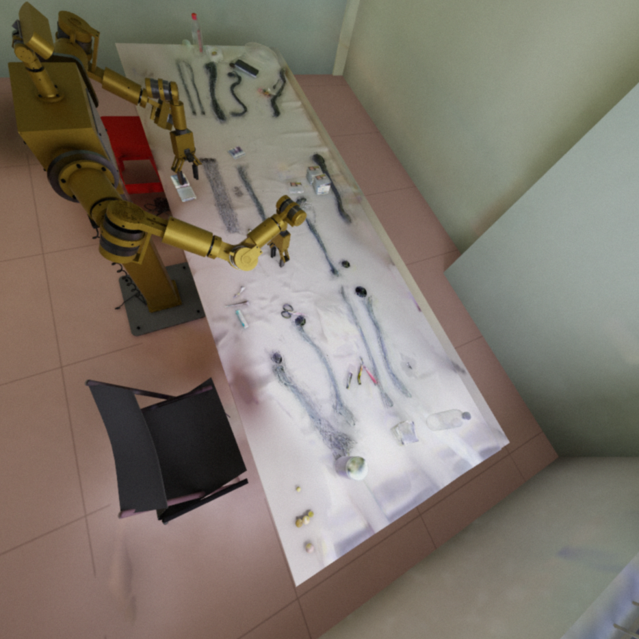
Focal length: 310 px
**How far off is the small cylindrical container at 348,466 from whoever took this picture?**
Around 101 centimetres.

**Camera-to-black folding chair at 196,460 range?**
It's about 151 centimetres away.

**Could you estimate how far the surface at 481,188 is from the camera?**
It's about 239 centimetres away.

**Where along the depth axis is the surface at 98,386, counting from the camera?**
It's roughly 118 centimetres from the lens.

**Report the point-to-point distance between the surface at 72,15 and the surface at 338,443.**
Roughly 185 centimetres.

